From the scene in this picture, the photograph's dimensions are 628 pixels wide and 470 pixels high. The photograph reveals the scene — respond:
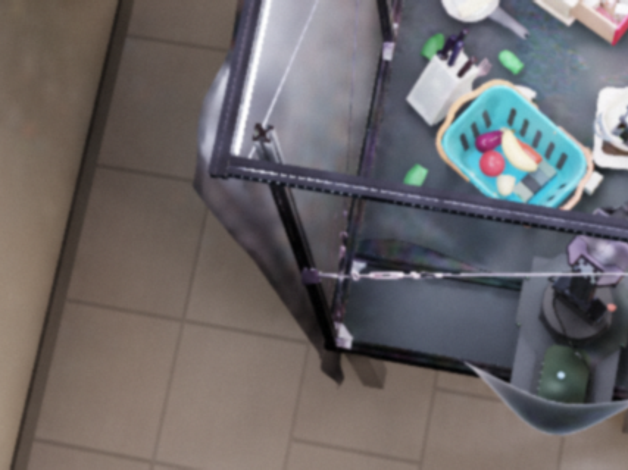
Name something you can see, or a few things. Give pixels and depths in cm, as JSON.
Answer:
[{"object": "white frying pan", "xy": [491, 11], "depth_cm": 293.2}, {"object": "purple toy eggplant", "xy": [487, 141], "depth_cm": 286.9}, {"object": "teal basket", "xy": [491, 94], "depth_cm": 280.9}]

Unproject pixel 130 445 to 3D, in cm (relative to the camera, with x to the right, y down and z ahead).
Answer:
(-43.8, 50.3, 362.1)

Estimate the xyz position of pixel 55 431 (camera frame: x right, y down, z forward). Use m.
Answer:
(-0.621, 0.471, 3.648)

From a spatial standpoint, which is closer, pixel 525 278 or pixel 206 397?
pixel 525 278

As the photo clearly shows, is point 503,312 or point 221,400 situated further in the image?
point 221,400

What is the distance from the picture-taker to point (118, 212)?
3752 mm

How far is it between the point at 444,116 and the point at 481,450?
96.1 centimetres

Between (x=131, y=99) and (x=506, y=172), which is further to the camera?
(x=131, y=99)

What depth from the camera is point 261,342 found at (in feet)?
11.952

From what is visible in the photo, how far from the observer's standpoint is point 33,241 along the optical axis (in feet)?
11.257

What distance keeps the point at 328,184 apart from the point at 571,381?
124.2 cm

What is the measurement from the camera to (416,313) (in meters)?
2.852

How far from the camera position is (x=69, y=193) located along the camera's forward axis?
3.640 meters

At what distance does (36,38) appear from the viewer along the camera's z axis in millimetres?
3229

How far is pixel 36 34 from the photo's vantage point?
322.5 cm

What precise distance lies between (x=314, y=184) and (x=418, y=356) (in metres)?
1.278

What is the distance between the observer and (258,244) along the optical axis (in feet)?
6.503

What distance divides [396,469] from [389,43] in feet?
3.634
